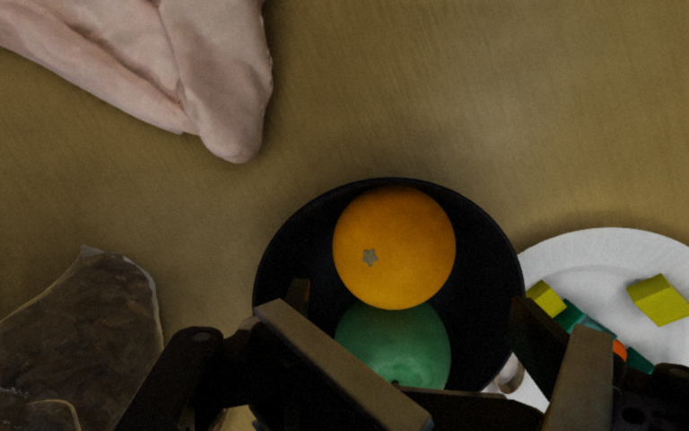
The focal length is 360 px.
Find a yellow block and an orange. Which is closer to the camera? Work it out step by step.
Yellow block: at (665, 294), depth ≈ 26.5 cm
Orange: at (403, 256), depth ≈ 19.4 cm
Comparison: 19.4 < 26.5
Closer: orange
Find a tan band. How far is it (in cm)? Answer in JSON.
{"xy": [519, 374], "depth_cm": 30.3}
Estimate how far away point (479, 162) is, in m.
0.271
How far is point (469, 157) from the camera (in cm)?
27.0
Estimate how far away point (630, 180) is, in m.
0.272
